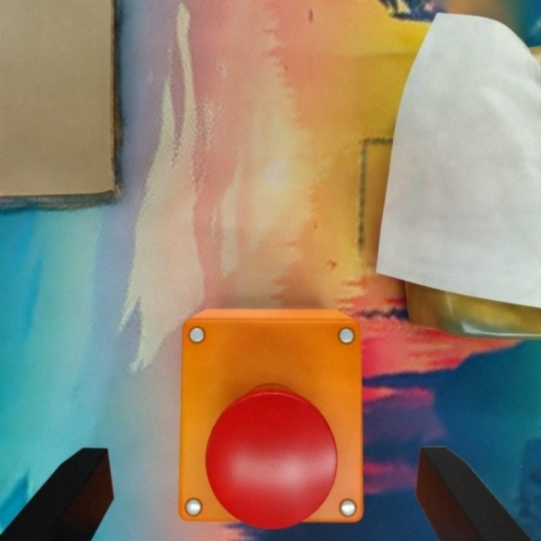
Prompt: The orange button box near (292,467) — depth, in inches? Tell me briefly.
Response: In this image, the depth of the orange button box near (292,467) is roughly 2.9in.

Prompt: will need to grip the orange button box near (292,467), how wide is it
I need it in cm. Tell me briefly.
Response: The width across the orange button box near (292,467) works out to 7.0cm.

